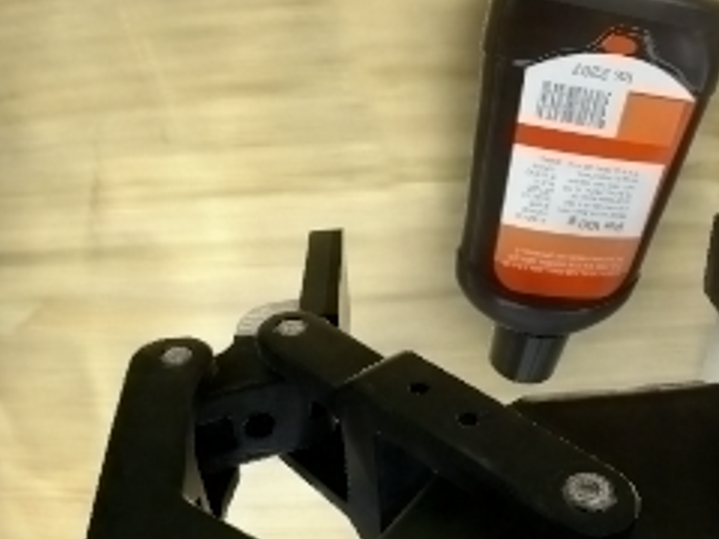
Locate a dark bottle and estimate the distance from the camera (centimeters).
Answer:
(591, 199), 22.6 centimeters

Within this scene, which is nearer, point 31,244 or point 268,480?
point 31,244

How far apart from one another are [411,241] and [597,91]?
0.096 meters

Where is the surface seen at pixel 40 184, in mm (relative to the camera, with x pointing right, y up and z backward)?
(-124, 33, -260)

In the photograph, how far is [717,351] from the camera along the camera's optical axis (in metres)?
0.291

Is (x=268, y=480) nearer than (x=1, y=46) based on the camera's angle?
No

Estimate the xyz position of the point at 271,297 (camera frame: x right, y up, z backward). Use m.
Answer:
(-0.036, -0.011, -0.289)

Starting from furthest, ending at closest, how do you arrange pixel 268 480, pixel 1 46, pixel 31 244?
pixel 268 480, pixel 31 244, pixel 1 46

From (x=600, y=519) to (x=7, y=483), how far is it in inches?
15.29

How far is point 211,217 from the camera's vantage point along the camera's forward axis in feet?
0.879

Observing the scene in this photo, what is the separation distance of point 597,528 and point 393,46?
0.191 meters

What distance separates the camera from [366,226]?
269 mm

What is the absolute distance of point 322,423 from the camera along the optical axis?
0.119 metres

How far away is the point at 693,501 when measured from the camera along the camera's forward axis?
0.077 metres

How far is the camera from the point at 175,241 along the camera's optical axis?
27.4 cm

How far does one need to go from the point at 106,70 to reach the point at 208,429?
16.7 cm

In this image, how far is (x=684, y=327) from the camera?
0.970 feet

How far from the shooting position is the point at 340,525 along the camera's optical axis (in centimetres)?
37.7
